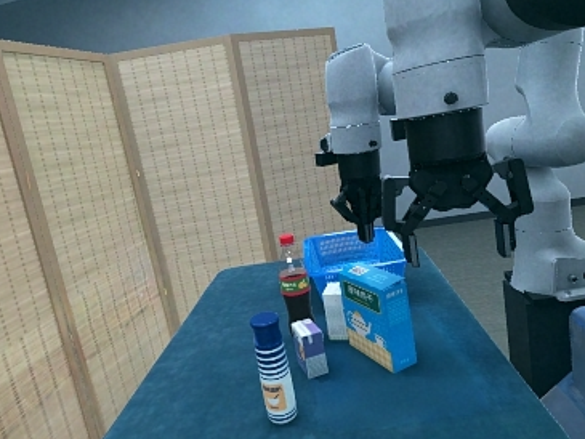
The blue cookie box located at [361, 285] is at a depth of 2.6 feet.
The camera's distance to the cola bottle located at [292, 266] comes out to 2.9 feet.
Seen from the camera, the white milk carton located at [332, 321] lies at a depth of 3.0 feet.
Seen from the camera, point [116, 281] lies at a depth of 5.3 feet.
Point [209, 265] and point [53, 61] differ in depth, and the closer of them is point [53, 61].
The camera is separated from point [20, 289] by 4.1 feet.
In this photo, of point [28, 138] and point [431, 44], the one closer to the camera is point [431, 44].
